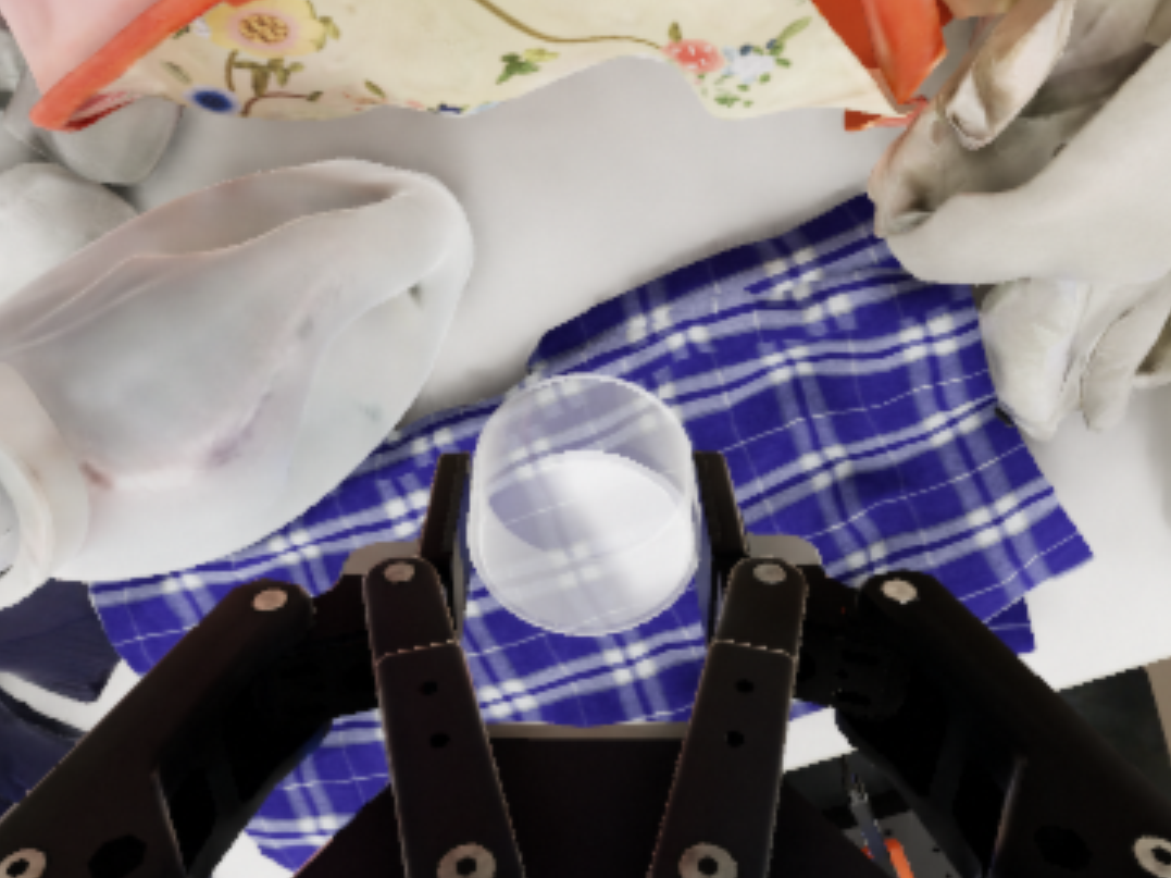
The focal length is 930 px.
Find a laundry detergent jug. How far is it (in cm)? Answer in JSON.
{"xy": [151, 363], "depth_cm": 25.3}
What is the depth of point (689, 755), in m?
0.108
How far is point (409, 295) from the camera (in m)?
0.391
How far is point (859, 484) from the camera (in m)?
0.483
